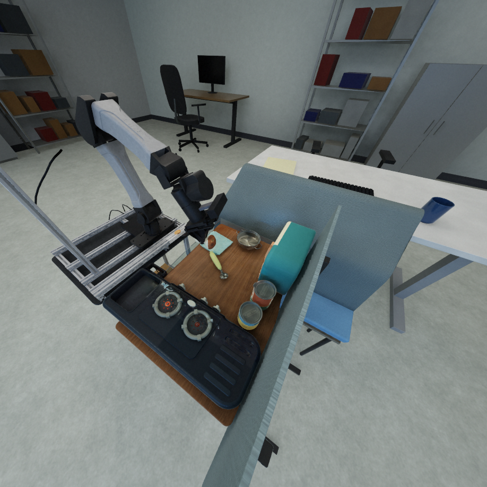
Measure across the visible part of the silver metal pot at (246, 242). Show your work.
Real size ≈ 9.9 cm
Edges: (237, 239), (260, 239)
Size in the image = 260 − 237 = 23 px
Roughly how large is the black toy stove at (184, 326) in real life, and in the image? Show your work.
Real size ≈ 47.3 cm
Edges: (128, 278), (249, 382)
Size in the image = √((249 − 128)² + (382 − 278)²) = 160 px
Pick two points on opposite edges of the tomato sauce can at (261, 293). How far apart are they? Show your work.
Real size ≈ 6.3 cm
Edges: (253, 288), (272, 299)
Size in the image = √((272 − 253)² + (299 − 288)²) = 22 px
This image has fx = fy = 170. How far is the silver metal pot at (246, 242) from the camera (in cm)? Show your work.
Distance from the camera = focal length × real size / size in the image = 170 × 9.9 / 23 = 73.2 cm
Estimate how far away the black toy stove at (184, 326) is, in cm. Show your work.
Distance from the camera = focal length × real size / size in the image = 170 × 47.3 / 160 = 50.3 cm
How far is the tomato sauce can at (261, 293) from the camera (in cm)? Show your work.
Distance from the camera = focal length × real size / size in the image = 170 × 6.3 / 22 = 48.7 cm
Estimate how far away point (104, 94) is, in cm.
41.8
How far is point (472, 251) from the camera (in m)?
0.69
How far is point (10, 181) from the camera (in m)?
0.36
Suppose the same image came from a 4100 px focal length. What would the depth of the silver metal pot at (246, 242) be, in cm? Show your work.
Distance from the camera = focal length × real size / size in the image = 4100 × 9.9 / 23 = 1764.8 cm
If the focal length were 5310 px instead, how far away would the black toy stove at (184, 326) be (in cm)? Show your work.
Distance from the camera = focal length × real size / size in the image = 5310 × 47.3 / 160 = 1569.8 cm
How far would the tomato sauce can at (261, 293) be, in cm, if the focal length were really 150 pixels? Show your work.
Distance from the camera = focal length × real size / size in the image = 150 × 6.3 / 22 = 43.0 cm
